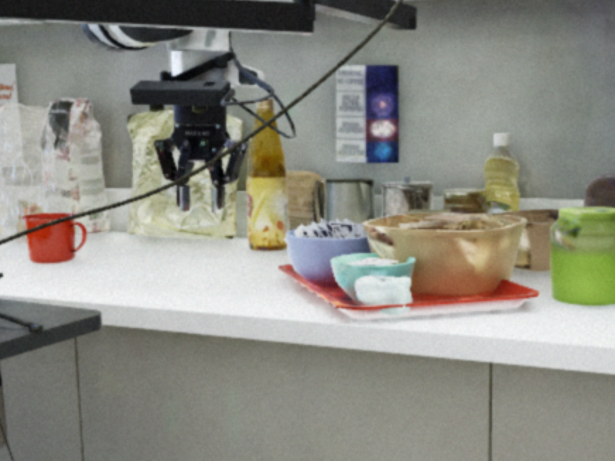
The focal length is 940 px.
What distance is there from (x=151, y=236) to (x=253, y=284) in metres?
0.637

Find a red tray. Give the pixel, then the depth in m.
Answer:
(482,303), 1.157 m

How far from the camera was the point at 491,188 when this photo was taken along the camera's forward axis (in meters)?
1.611

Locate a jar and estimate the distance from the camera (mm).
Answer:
(595, 232), 1168 mm

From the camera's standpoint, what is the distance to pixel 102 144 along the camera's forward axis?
208.9 cm

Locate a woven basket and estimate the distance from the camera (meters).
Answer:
(484, 251), 1.212 meters

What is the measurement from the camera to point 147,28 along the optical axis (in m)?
1.250

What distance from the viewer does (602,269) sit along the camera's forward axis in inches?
46.21

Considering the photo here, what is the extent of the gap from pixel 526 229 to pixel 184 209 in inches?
19.85

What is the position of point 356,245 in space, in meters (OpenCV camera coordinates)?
(0.068, 0.020, 1.297)

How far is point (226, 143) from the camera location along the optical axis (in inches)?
52.90

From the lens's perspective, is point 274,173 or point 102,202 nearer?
point 274,173

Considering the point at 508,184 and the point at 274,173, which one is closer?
the point at 508,184

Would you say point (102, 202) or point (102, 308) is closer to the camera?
point (102, 308)

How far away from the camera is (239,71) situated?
1337 mm

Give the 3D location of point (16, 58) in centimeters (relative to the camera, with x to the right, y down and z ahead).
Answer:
(-65.0, -38.3, 216.8)

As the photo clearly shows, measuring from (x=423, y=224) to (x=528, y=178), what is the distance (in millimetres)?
399

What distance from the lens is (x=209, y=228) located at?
6.171 ft

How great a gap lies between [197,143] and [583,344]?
2.052ft

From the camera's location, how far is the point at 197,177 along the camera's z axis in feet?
6.266
